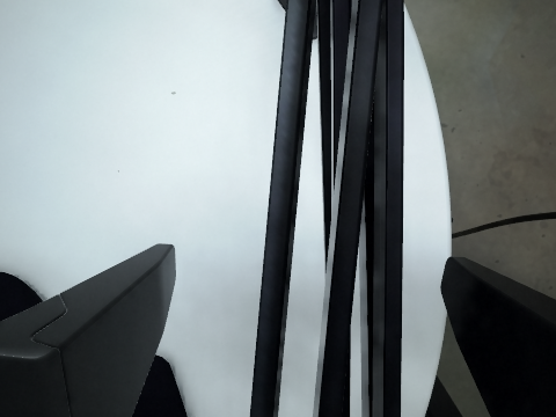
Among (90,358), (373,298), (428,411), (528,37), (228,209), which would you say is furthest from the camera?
(528,37)

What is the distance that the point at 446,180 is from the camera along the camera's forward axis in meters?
0.315

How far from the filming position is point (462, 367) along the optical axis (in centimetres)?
101.0

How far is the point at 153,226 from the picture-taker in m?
0.335

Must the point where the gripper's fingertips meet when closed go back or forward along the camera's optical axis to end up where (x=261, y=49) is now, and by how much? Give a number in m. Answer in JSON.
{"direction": "forward", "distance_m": 0.206}

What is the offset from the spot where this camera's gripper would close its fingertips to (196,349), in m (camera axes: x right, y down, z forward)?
(-0.069, 0.089, 0.222)

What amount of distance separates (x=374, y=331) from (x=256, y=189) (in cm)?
21.0

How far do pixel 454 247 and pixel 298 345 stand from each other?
2.530 feet

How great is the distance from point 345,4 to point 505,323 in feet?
0.255

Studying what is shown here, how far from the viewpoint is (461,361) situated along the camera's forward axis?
1.010m

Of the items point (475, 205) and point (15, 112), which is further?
point (475, 205)

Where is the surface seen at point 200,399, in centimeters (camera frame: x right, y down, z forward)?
(-5.8, 14.3, 33.9)

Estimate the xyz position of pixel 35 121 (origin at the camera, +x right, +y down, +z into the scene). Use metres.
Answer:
(-0.179, -0.065, 0.338)

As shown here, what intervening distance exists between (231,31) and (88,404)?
29.6cm

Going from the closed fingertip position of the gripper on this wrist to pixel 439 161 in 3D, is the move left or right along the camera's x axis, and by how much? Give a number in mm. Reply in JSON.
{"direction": "right", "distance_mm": 106}

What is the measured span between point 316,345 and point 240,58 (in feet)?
0.710

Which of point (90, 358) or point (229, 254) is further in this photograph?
point (229, 254)

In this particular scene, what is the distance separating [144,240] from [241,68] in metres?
0.144

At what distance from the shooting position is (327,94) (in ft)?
0.429

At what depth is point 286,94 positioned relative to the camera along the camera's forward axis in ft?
0.260

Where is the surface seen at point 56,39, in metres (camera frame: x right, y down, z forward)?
(-0.162, -0.123, 0.333)

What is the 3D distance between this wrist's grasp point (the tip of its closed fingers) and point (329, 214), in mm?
24

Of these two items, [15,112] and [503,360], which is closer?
[503,360]

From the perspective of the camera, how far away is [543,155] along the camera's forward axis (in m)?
0.970

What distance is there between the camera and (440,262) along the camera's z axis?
1.044 feet

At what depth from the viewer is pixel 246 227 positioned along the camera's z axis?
1.079ft

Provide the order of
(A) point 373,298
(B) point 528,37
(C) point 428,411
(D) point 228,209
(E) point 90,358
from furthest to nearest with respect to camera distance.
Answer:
(B) point 528,37, (C) point 428,411, (D) point 228,209, (A) point 373,298, (E) point 90,358
